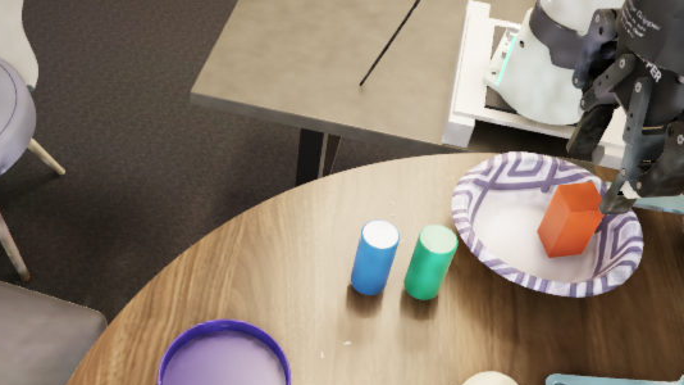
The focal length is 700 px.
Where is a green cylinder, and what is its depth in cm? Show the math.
Pixel: (427, 249)
Edges: (412, 256), (448, 268)
Size in pixels = √((448 − 412)² + (268 − 256)²) = 38 px
Real size ≈ 2.8 cm
Distance = focal length × real size / size in pixels = 700 × 2.8 / 38 = 51.6 cm
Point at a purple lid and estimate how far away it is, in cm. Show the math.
Pixel: (237, 381)
Edges: (156, 383), (290, 383)
Size in pixels = 290 − 156 = 134 px
Real size ≈ 9.6 cm
Distance = focal length × real size / size in pixels = 700 × 9.6 / 134 = 50.1 cm
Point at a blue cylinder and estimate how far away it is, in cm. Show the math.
Pixel: (368, 259)
Edges: (356, 253), (393, 262)
Size in pixels = √((393 − 356)² + (262 − 253)²) = 38 px
Real size ≈ 2.9 cm
Distance = focal length × real size / size in pixels = 700 × 2.9 / 38 = 53.4 cm
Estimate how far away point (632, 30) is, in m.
0.415
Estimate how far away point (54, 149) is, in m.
2.143
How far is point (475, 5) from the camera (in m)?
1.178
